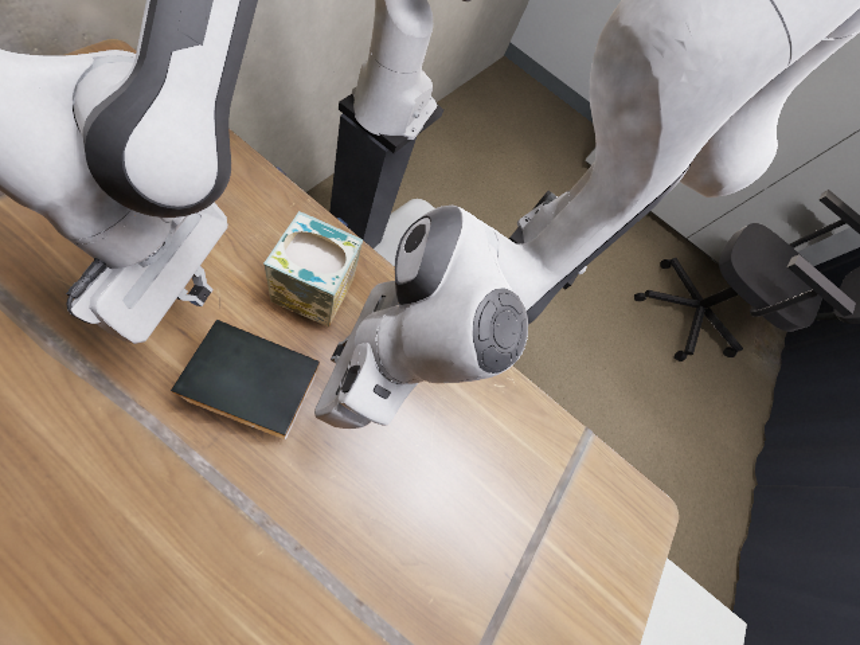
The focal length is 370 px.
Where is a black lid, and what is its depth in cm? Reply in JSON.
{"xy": [245, 387], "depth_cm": 51.4}
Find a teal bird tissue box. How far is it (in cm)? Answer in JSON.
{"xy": [315, 258], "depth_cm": 59.6}
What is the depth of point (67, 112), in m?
0.313
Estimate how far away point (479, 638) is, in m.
0.539
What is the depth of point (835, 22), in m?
0.214
